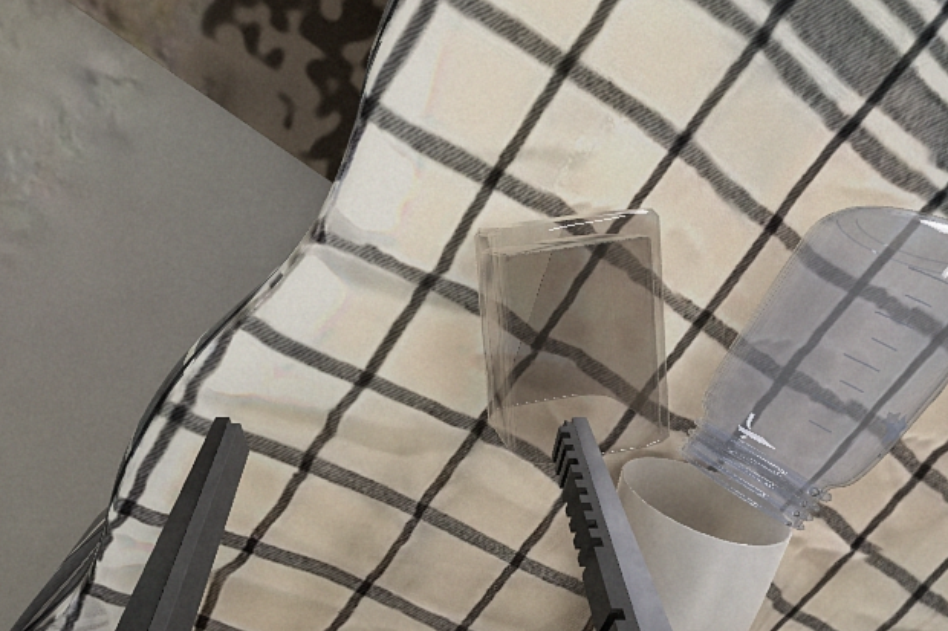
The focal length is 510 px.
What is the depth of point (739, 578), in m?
0.198
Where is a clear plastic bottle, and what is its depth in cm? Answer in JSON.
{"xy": [886, 284], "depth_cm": 18.4}
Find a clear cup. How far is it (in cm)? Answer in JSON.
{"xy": [587, 277], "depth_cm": 17.0}
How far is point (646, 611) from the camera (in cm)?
9.2
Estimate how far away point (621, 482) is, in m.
0.233
